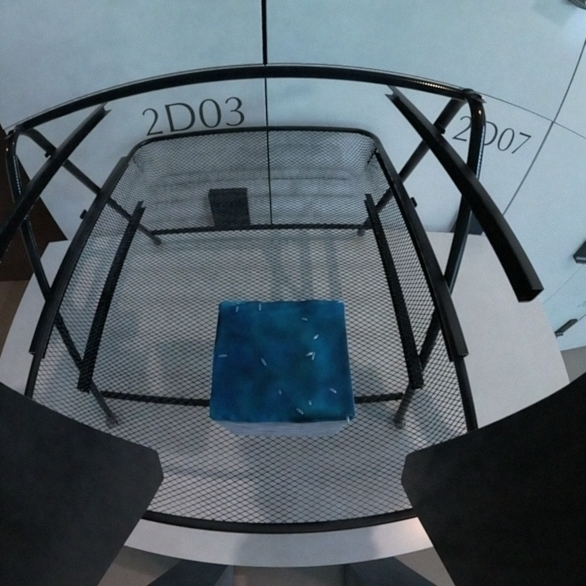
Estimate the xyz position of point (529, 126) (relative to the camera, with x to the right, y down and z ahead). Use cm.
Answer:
(31.2, -22.0, 26.4)

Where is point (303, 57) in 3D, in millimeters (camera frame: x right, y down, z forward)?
(10, -234, 233)

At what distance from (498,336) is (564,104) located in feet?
1.095

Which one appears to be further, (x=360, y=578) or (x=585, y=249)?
(x=360, y=578)

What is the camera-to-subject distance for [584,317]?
0.755 metres

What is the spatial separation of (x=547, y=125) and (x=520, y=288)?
36.9cm

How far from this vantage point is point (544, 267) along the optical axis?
0.512 metres

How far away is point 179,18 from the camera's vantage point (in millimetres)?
185

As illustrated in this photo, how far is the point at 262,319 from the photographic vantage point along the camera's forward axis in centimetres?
13.2

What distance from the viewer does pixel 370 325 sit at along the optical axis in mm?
322

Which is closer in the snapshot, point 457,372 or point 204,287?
point 457,372

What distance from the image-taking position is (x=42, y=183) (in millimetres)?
149

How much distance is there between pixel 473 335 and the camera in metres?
0.315

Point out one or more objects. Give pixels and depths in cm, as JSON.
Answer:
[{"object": "black mesh rack", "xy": [482, 205], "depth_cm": 12.8}, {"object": "blue cube", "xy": [261, 354], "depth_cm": 12.3}]

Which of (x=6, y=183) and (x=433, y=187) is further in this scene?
(x=6, y=183)

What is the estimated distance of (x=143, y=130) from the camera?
0.948ft

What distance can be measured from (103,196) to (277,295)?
21.5 cm

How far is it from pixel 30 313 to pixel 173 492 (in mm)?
329
